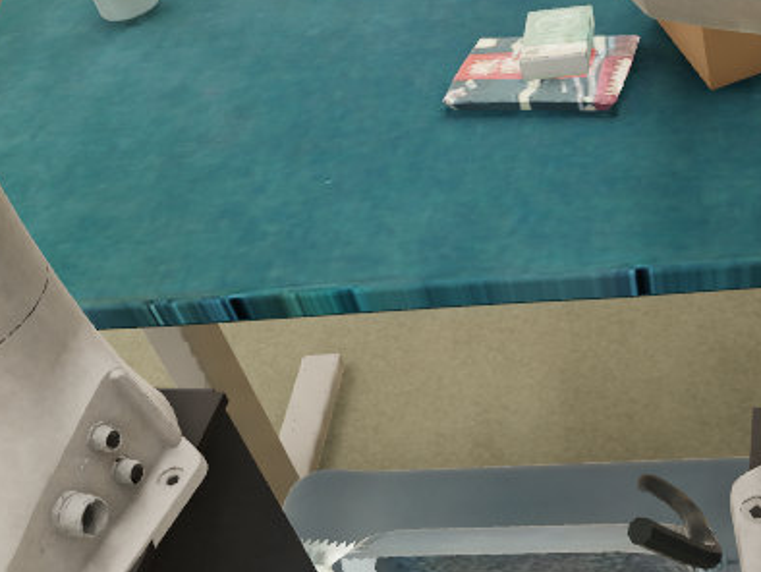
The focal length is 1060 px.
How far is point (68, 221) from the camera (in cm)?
86.3
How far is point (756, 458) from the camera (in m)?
0.566
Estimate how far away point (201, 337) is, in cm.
130.8
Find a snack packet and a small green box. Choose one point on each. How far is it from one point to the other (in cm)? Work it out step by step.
Snack packet: pixel (501, 87), depth ≈ 85.5 cm
Small green box: pixel (566, 28), depth ≈ 86.2 cm
Offset across the image ≈ 7.3 cm
Depth offset = 86.2 - 85.5 = 0.7 cm
Distance = √(offset across the image² + depth offset²) = √(7.3² + 0.7²) = 7.3 cm
